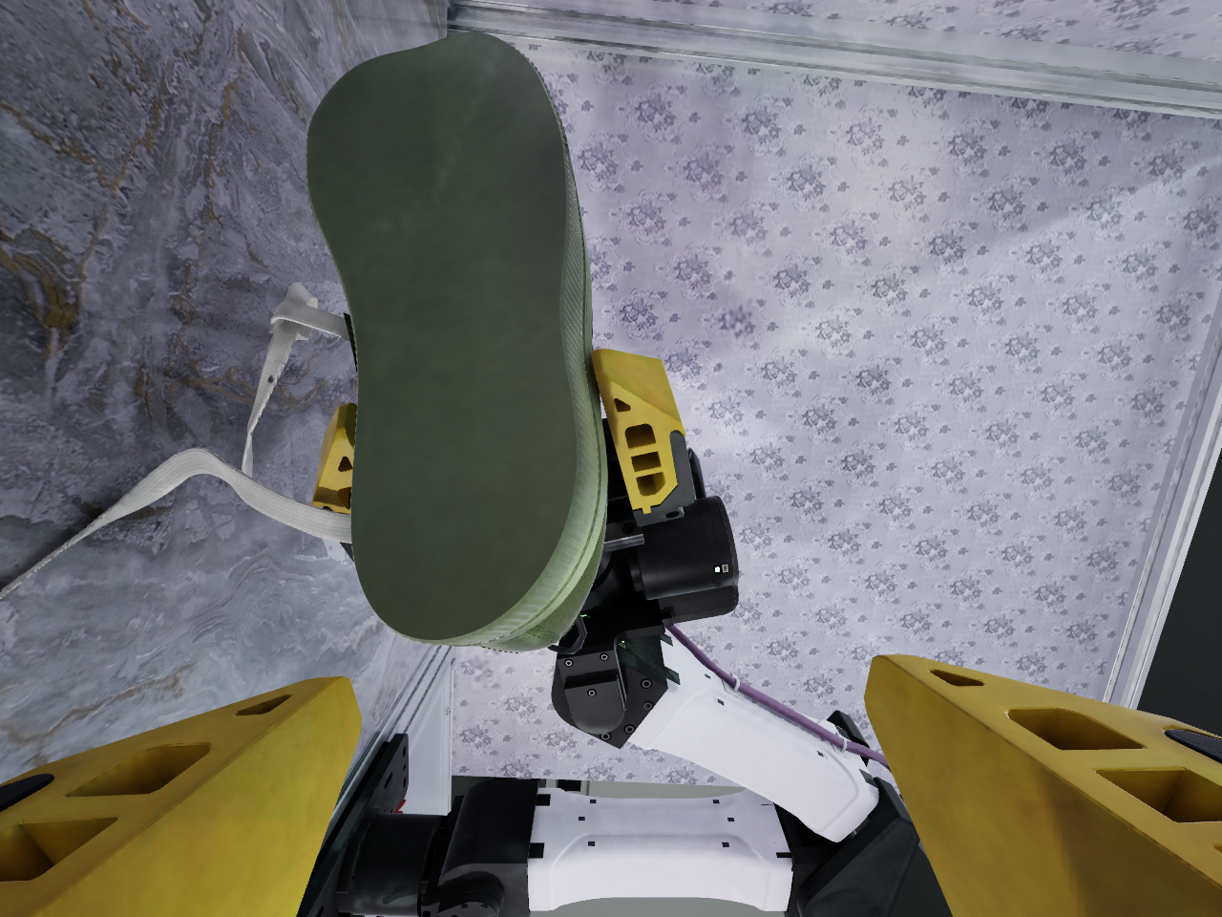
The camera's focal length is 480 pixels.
Could you tell me whether the olive green shoe near (x=515, y=460) would fit into a gap 0.12 metres wide?
Answer:
Yes
The lace near (x=246, y=491) and the olive green shoe near (x=515, y=460): which one is nearer to the camera? Tell me briefly.
Answer:
The olive green shoe.
